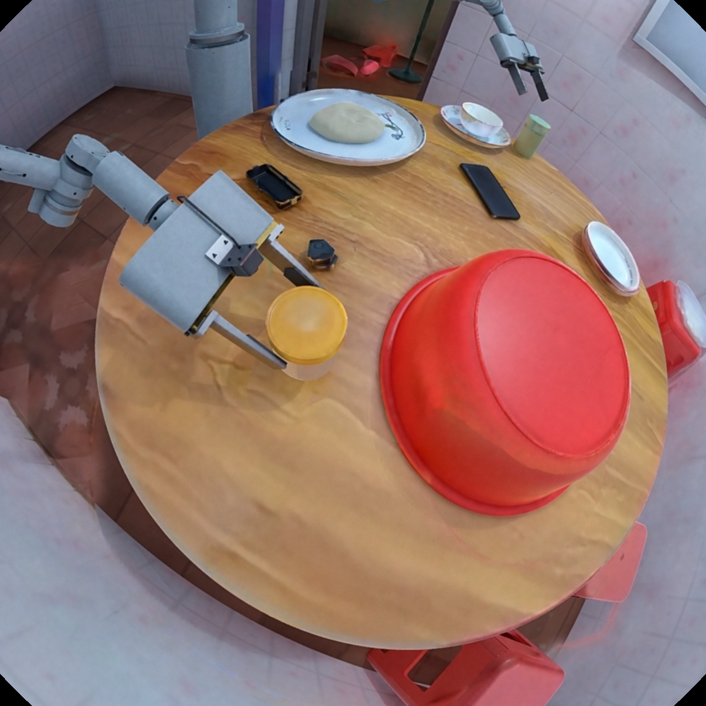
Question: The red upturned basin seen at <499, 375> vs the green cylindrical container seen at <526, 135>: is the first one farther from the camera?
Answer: no

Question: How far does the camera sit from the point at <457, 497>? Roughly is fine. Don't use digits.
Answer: thirty-seven centimetres

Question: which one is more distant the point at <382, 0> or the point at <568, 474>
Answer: the point at <382, 0>

